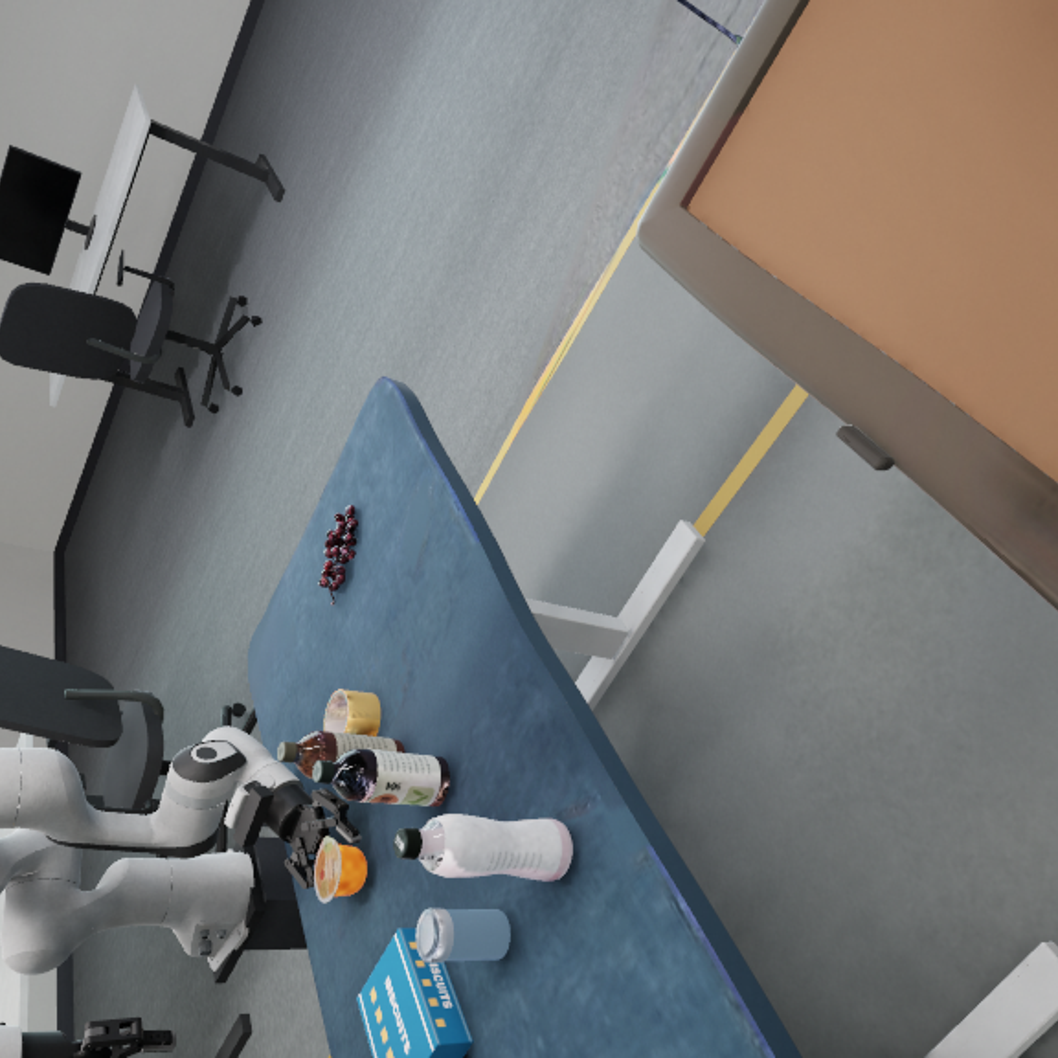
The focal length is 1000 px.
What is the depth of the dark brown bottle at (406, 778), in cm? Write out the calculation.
Actual size: about 15.8 cm
Endpoints: (334, 773), (449, 781)
Size in pixels = sqrt((449 - 334)^2 + (781 - 773)^2) = 115 px
Distance = focal length * actual size / size in pixels = 1000 * 15.8 / 115 = 137.4 cm
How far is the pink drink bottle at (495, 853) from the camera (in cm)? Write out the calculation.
Actual size: about 5.4 cm
Endpoints: (495, 873), (497, 821)
Size in pixels = sqrt((497 - 495)^2 + (873 - 821)^2) = 52 px
Distance = focal length * actual size / size in pixels = 1000 * 5.4 / 52 = 103.8 cm
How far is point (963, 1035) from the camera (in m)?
1.405
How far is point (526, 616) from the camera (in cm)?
132.2
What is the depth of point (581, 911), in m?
1.073
